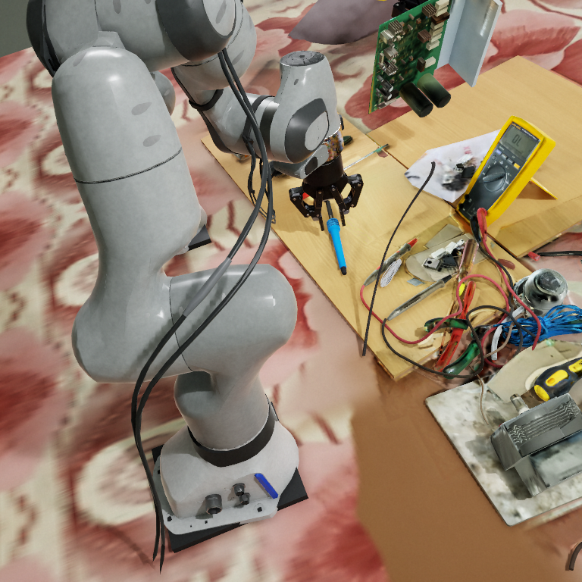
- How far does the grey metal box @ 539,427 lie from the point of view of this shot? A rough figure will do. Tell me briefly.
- Looks like 0.84 m.
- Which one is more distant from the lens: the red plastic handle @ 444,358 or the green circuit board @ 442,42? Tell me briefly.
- I think the green circuit board.
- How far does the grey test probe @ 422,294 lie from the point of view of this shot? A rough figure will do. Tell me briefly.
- The camera is 1.12 m from the grey test probe @ 422,294.
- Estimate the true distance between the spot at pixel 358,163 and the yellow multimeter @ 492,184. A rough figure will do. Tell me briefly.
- Somewhere around 0.33 m.
